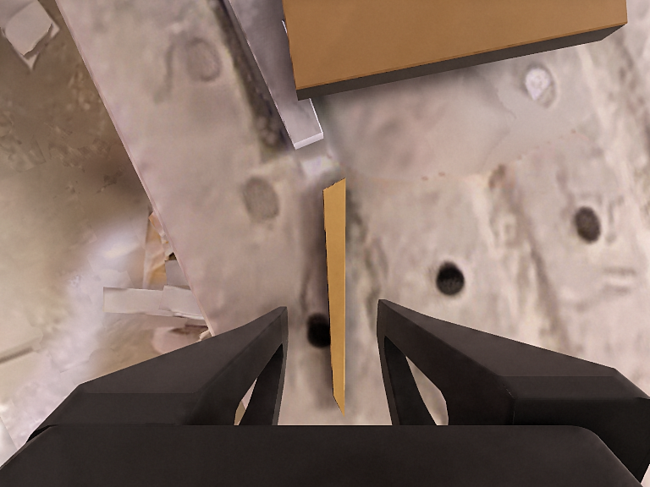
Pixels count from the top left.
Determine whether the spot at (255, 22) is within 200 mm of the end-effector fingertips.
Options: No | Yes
Yes
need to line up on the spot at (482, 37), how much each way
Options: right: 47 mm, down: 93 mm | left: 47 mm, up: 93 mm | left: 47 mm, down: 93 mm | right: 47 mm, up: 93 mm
right: 47 mm, up: 93 mm
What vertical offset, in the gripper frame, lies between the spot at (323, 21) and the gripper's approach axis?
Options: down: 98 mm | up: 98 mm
up: 98 mm
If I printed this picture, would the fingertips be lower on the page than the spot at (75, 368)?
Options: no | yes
no
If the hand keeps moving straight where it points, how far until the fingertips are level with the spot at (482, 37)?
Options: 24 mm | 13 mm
13 mm
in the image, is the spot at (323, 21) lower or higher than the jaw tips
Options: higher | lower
higher
